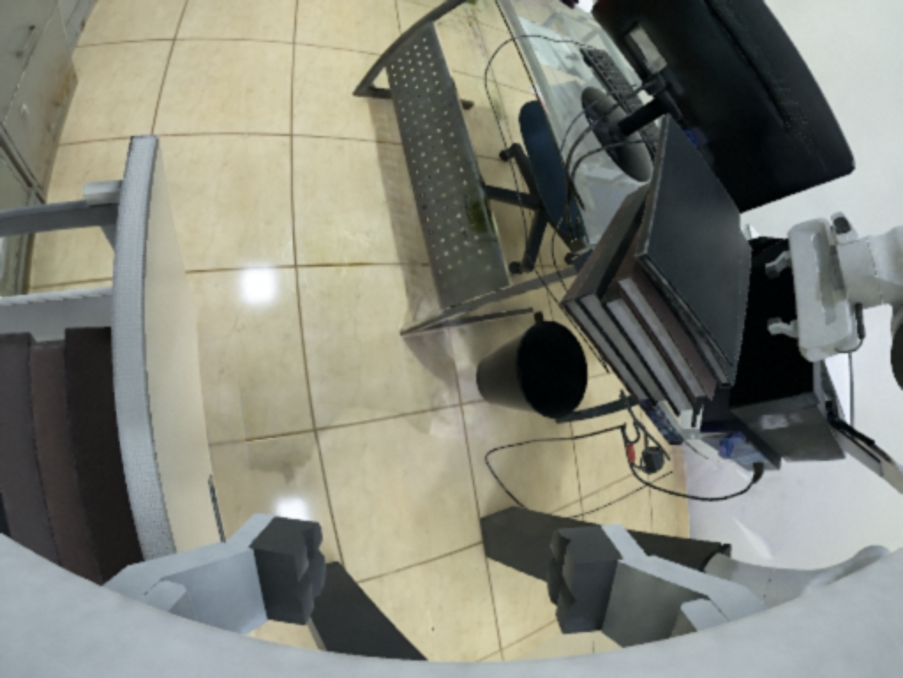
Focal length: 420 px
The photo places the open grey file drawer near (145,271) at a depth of 12.3 centimeters.
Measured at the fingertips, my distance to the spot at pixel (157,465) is 10.2 centimeters.
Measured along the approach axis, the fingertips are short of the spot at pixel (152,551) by 2.1 centimeters.
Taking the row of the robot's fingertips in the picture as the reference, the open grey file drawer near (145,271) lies above it.
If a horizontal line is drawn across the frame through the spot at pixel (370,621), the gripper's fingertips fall above it.
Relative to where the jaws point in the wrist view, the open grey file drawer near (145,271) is 7.0 centimeters up.
